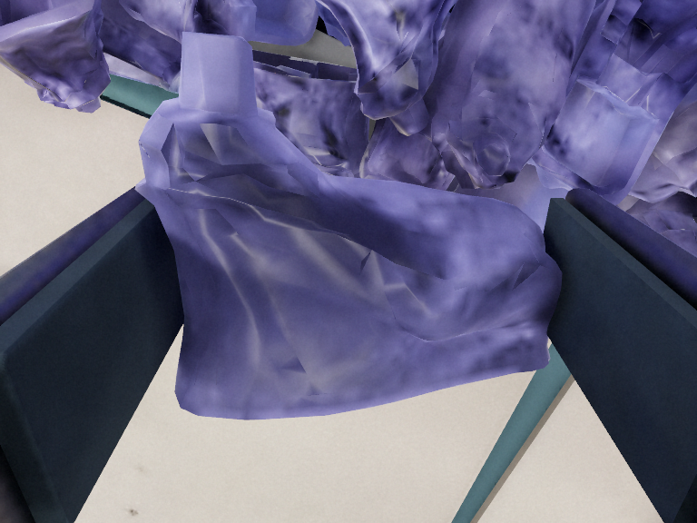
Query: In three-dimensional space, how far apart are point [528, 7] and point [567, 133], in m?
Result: 0.036
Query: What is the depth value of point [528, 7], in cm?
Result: 11.4
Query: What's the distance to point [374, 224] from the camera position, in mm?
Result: 65
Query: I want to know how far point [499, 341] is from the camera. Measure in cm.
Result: 7.3
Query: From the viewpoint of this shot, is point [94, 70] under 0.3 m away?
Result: Yes.
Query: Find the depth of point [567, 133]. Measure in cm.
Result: 13.3
